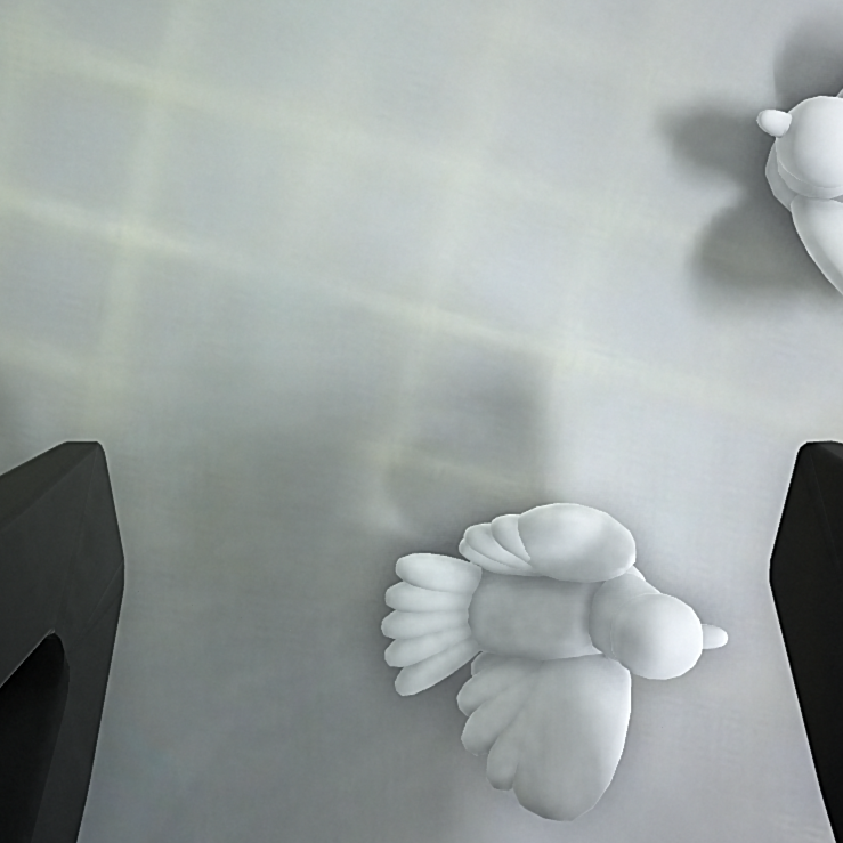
Find the distance between pixel [536, 586] and the camera. Don't use digits.
=> One hundred four millimetres.
Would lining up on pixel [102, 121] mean heading right? Yes or no?
=> No.
If the jaws kept going straight ahead, would they pass within 50 millimetres of pixel [536, 586]? Yes or no?
=> Yes.
Vertically, in the gripper's view, how far is pixel [102, 121] from the jaws' center line? Don't use digits.
=> Eighteen millimetres up.
How much more forward travel do the fingers need to be level with pixel [102, 121]? Don't use digits.
=> Forty-one millimetres.
